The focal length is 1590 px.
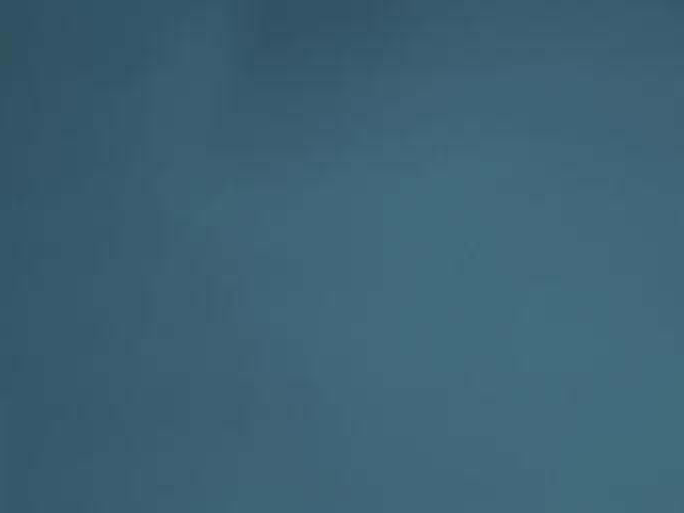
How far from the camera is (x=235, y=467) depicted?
11.3 cm

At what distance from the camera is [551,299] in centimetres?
10.7

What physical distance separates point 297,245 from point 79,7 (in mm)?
21

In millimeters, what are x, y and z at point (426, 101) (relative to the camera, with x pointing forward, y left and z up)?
(103, -5, 10)

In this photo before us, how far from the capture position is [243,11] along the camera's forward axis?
0.336ft

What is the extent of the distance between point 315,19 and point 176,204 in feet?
0.052

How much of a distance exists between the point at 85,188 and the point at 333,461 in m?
0.025

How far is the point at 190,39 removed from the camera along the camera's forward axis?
10.3cm

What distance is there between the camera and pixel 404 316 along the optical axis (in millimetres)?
108

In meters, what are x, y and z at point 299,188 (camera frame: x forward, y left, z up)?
(0.106, 0.003, 0.004)

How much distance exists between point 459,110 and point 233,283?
1.9cm

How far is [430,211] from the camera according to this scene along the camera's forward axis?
0.106 metres

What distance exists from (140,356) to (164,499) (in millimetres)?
11

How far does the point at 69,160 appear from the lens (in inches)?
4.19

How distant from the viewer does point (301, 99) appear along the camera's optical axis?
104mm

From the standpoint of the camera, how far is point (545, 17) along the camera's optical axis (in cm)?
10.1

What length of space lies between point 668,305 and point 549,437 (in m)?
0.013

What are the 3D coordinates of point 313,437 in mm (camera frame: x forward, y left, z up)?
(112, 2, -13)
